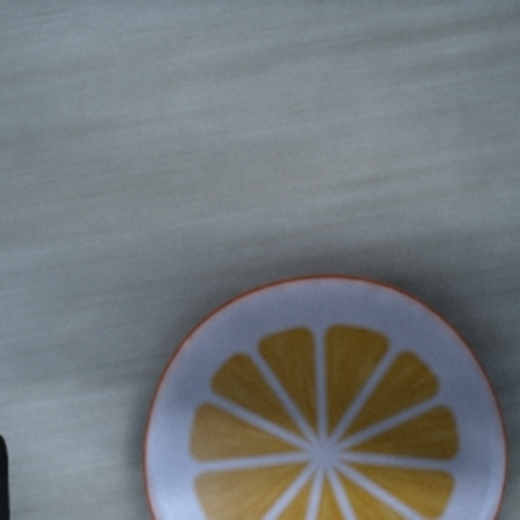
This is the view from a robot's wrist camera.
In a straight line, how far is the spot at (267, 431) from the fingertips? 1.9 cm.
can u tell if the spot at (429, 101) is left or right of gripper Right.
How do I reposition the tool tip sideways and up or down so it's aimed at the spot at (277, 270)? Left by 0.3 cm; up by 2.5 cm.
